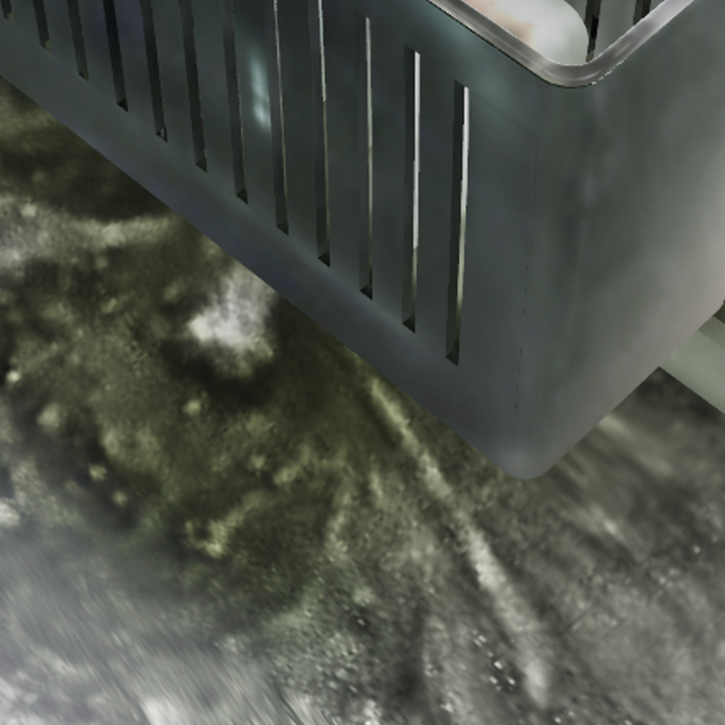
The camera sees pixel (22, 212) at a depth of 54cm.
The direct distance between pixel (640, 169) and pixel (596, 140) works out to 2cm.
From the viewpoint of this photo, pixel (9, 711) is 47cm away.
